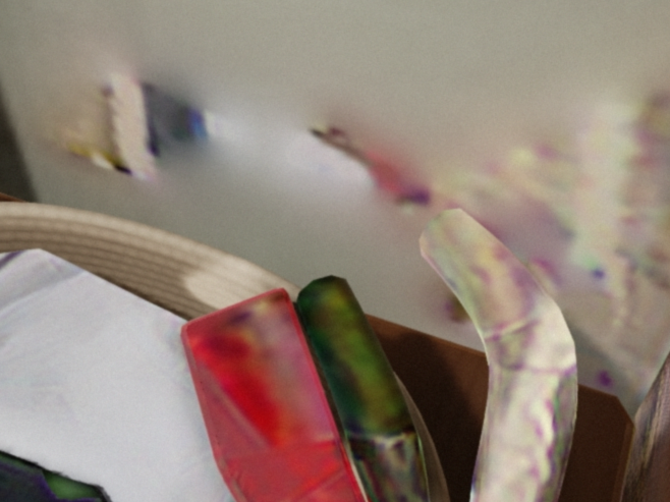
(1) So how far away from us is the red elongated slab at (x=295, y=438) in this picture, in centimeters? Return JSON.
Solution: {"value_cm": 26.7}
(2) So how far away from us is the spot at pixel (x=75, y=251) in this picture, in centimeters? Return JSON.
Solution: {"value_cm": 37.0}
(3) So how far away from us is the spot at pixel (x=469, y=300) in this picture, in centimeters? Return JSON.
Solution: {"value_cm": 29.2}
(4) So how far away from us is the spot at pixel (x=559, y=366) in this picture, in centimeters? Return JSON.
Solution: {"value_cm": 25.3}
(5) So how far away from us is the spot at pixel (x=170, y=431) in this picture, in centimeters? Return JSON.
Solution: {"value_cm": 27.9}
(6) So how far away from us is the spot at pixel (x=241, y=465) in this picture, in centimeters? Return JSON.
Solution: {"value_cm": 26.0}
